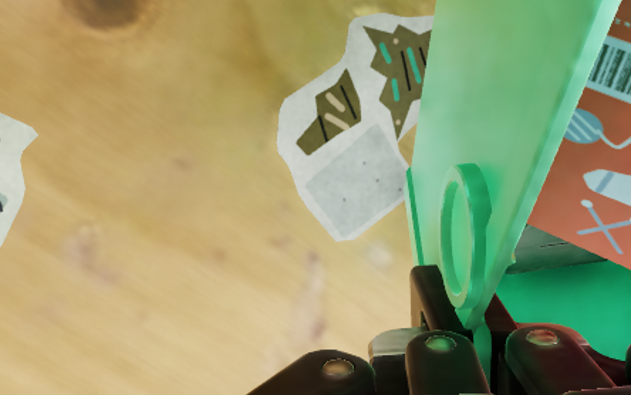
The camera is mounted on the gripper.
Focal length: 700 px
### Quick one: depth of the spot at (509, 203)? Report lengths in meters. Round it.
0.09 m.

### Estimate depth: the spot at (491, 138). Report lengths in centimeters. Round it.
11 cm.

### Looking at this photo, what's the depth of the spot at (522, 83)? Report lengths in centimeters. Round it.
9 cm.

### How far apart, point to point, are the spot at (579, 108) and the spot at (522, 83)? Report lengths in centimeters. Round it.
4 cm.

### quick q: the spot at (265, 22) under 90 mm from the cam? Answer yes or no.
No.

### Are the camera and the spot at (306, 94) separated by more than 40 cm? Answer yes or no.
No.

